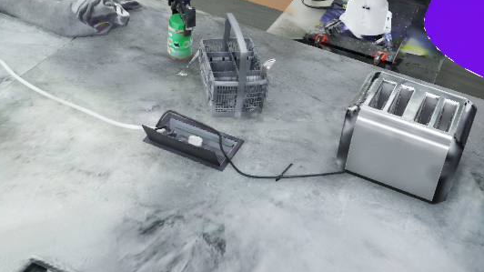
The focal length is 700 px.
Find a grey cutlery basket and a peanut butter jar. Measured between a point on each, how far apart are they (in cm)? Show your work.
Grey cutlery basket: pixel (230, 83), depth ≈ 184.9 cm
Peanut butter jar: pixel (178, 44), depth ≈ 209.5 cm
Offset across the image ≈ 19.2 cm
Depth offset = 209.5 - 184.9 = 24.6 cm
Total distance = √(offset across the image² + depth offset²) = √(19.2² + 24.6²) = 31.2 cm
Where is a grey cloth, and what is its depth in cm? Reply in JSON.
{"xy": [98, 3], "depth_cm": 223.0}
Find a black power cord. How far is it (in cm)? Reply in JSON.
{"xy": [174, 135], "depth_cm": 183.8}
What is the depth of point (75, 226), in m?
1.528
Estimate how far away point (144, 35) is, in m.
2.232
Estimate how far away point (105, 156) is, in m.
1.731
